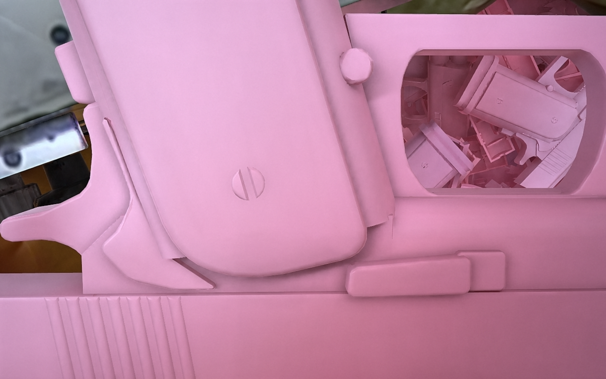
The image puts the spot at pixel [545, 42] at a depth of 8.8 centimetres.
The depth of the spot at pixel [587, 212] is 8.8 centimetres.
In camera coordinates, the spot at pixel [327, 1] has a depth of 8.0 centimetres.
